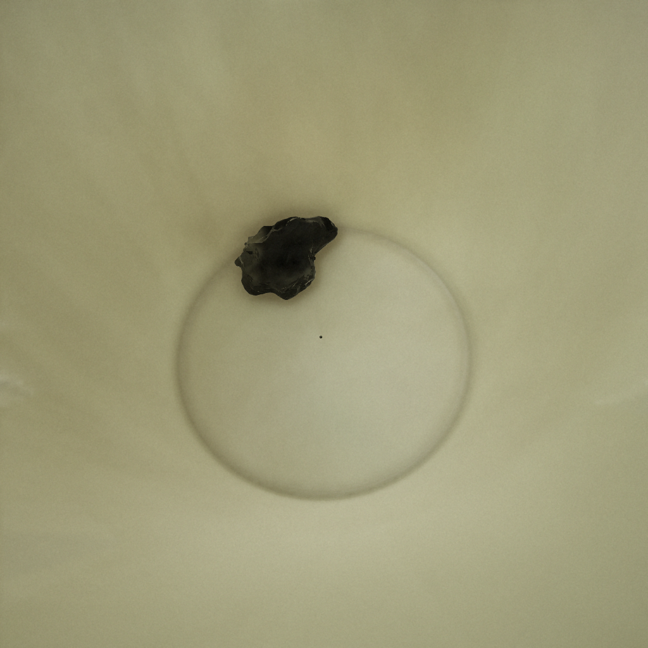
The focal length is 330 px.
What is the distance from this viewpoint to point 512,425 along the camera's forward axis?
0.336 feet

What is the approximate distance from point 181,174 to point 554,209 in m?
0.207

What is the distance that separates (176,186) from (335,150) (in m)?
0.109

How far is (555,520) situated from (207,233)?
0.245 metres

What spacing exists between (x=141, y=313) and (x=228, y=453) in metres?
0.101

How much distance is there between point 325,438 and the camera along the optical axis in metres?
0.190

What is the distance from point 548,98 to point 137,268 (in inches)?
9.20

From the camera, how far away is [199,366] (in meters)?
0.216

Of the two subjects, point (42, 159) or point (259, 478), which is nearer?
point (42, 159)

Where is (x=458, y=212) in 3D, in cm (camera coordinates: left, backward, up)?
(-8.6, -19.4, 7.1)

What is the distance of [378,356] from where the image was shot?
8.39 inches

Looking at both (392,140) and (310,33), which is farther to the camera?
(392,140)

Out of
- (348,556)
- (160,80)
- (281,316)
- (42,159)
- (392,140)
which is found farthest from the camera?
(281,316)

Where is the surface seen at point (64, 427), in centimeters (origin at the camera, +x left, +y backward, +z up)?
(7.6, -7.4, -3.0)

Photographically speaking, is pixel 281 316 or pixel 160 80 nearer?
pixel 160 80

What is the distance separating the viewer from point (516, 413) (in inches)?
4.29

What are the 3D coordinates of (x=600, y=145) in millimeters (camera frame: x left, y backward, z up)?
(-104, -83, 67)

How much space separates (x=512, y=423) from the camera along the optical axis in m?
0.105

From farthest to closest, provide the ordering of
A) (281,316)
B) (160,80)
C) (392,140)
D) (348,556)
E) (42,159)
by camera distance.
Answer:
(281,316) → (392,140) → (160,80) → (42,159) → (348,556)

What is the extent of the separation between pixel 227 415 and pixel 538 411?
17.2 cm

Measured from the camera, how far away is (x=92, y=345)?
0.127 metres

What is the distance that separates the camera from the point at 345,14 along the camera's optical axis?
5.05 inches

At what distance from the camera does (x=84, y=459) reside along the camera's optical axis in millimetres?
68
